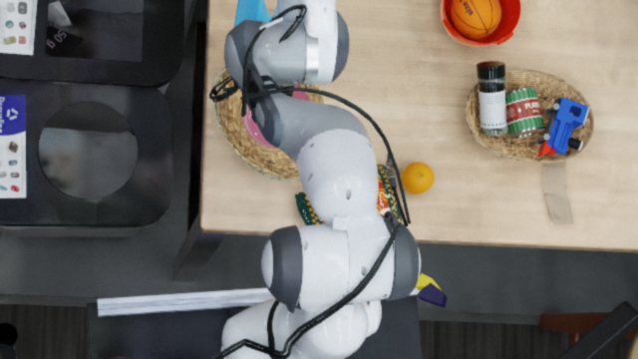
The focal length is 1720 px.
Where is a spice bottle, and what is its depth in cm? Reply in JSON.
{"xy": [489, 119], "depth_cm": 294.5}
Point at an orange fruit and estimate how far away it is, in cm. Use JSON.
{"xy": [417, 177], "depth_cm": 292.7}
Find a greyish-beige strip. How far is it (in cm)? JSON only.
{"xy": [553, 200], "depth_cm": 300.9}
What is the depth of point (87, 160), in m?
3.640
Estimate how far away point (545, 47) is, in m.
3.057
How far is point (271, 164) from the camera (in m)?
2.897
